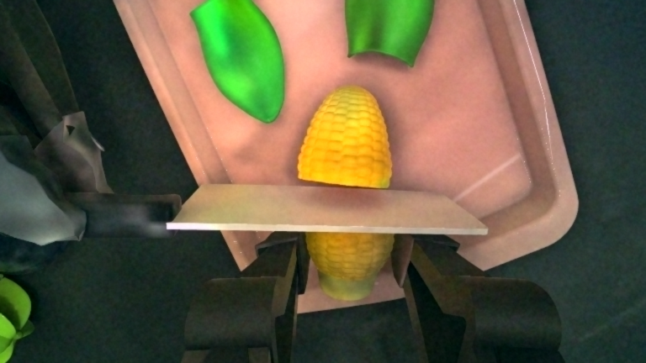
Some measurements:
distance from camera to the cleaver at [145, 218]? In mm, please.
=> About 113 millimeters from the camera.
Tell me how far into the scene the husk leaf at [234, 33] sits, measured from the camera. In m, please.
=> 0.154 meters or so.
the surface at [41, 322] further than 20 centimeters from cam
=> yes
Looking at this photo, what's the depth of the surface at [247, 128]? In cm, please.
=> I'd estimate 17.5 centimeters.
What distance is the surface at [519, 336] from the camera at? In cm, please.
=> That's 8.4 centimeters.
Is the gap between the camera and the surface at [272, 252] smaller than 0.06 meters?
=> no
